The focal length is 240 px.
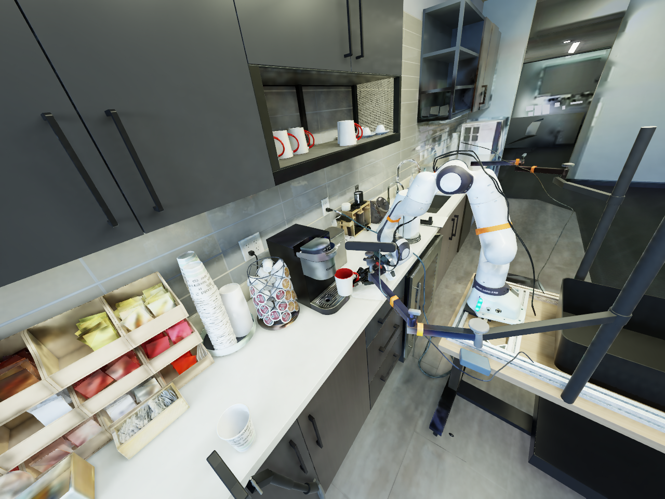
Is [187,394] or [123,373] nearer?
[123,373]

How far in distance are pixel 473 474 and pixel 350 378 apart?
0.858 m

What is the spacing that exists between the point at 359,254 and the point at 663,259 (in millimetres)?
1163

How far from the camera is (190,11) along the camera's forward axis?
548 mm

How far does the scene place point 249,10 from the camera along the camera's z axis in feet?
2.128

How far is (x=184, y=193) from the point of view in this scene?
0.619 metres

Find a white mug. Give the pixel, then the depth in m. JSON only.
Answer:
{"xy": [344, 283], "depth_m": 1.091}

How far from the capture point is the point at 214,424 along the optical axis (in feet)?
2.450

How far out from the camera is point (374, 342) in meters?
1.221

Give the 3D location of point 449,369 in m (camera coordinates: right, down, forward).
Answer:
(0.834, 0.856, 1.699)

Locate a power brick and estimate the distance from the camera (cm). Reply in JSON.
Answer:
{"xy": [466, 358], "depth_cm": 89.7}

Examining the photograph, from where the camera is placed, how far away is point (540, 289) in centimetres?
117.5

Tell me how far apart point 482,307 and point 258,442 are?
3.280ft

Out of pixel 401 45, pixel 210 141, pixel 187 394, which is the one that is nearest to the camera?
pixel 210 141

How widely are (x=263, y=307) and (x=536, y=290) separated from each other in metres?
1.304

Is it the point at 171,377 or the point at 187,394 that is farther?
the point at 171,377

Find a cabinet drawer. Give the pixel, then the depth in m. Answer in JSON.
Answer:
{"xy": [386, 365], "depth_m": 1.483}

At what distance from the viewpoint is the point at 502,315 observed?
1027 millimetres

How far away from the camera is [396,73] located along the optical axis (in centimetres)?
133.3

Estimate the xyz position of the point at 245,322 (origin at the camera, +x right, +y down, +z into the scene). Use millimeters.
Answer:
(-368, 310, 1011)
